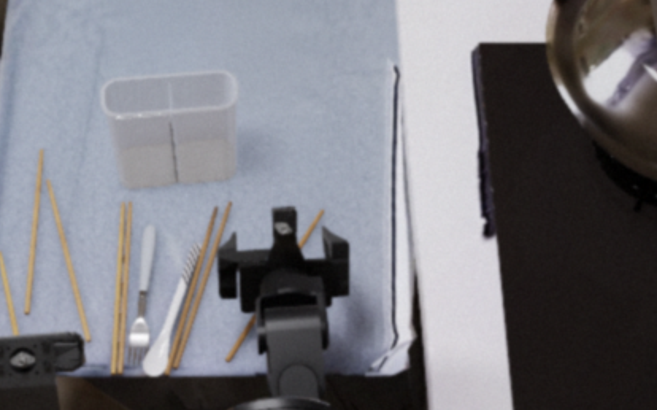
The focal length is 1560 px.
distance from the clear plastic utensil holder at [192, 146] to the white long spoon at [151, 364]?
About 0.9 ft.
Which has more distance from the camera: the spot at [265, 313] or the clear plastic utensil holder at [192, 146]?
The clear plastic utensil holder at [192, 146].
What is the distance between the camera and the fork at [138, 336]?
About 6.0 ft.
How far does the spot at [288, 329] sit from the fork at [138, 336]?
About 0.9 ft.
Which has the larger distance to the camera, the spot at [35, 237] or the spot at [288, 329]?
The spot at [35, 237].
